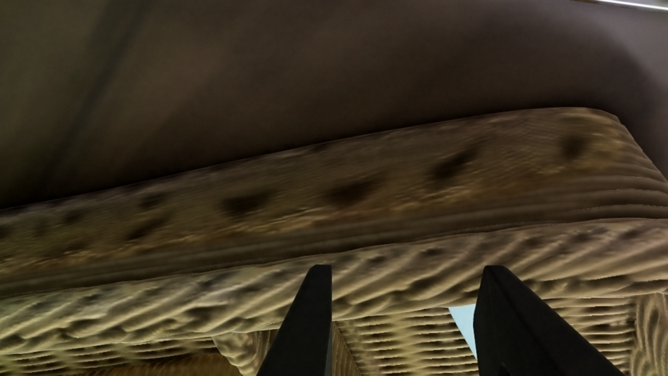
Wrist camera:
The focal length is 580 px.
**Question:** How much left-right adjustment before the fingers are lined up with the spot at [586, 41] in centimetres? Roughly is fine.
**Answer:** 6 cm to the right.

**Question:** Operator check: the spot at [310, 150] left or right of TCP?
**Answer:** Left.

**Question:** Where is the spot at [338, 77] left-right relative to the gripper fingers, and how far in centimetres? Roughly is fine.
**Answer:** 1 cm to the left.

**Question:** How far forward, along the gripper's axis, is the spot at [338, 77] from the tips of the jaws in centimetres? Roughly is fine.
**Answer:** About 9 cm.

